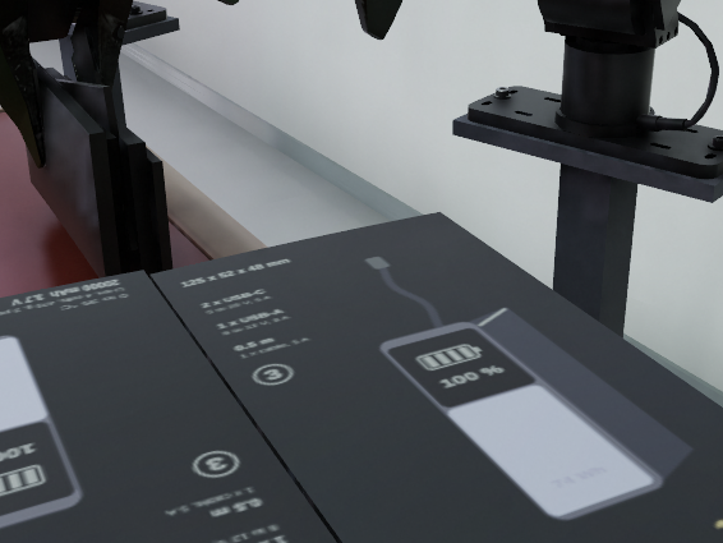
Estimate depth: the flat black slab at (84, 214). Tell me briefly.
The z-distance from the camera to the flat black slab at (84, 214) is 0.60 meters.
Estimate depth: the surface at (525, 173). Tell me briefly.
The z-distance from the camera to the surface at (525, 173) is 2.16 meters.
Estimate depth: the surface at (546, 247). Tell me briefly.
The z-distance from the camera to the surface at (546, 247) is 2.16 meters.
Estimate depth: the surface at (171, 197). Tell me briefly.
The z-distance from the camera to the surface at (171, 197) is 0.76 meters.
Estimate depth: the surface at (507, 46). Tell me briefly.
The z-distance from the camera to the surface at (507, 46) is 2.11 meters.
